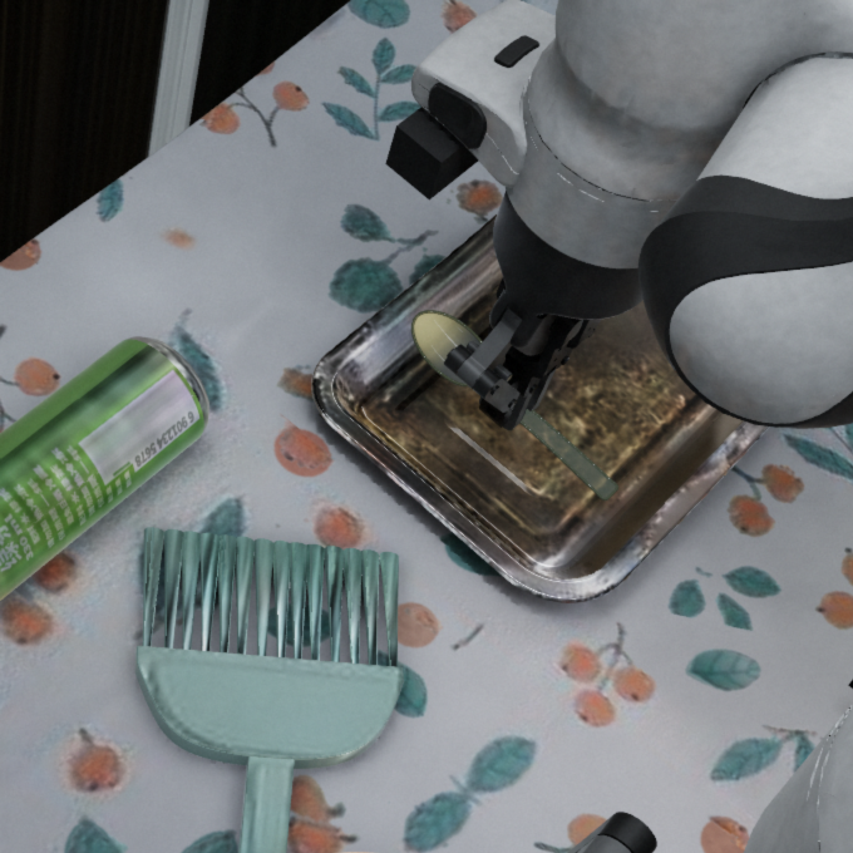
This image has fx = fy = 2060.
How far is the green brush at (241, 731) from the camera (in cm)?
88.8
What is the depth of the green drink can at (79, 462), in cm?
90.8
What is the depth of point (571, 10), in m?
0.757
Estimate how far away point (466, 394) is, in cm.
102.8
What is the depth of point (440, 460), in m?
1.005
